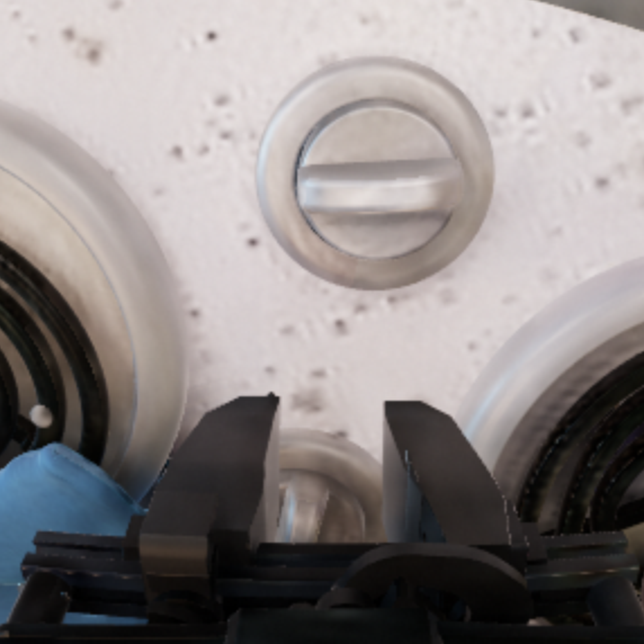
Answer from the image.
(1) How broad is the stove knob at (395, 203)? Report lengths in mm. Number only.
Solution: 36
